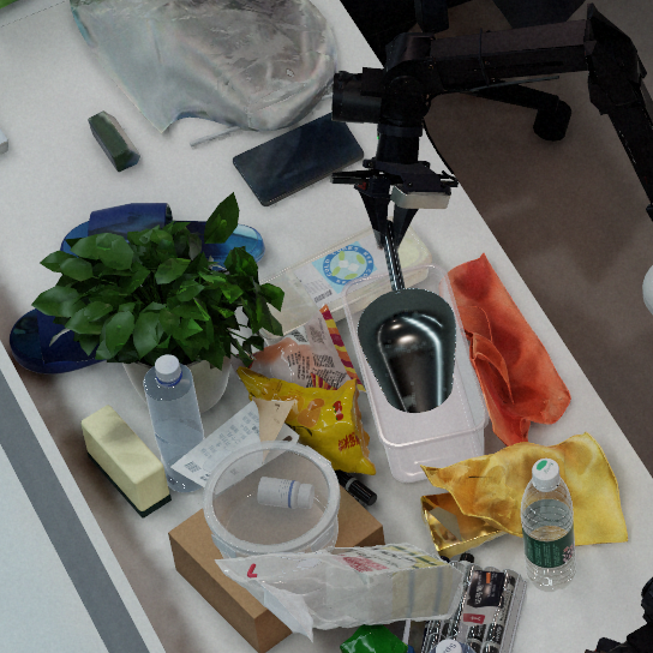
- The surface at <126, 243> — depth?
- 4.68 metres
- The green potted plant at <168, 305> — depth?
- 4.64 metres
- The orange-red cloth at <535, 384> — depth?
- 4.74 metres
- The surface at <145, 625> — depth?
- 4.19 metres
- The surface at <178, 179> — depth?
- 5.03 metres
